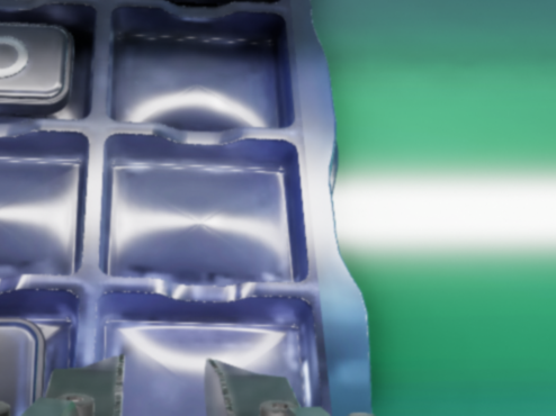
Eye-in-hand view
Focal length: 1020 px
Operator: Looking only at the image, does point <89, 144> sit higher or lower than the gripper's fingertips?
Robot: higher
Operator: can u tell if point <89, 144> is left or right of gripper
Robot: left
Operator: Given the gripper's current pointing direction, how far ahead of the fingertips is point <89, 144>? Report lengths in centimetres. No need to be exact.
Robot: 12 cm
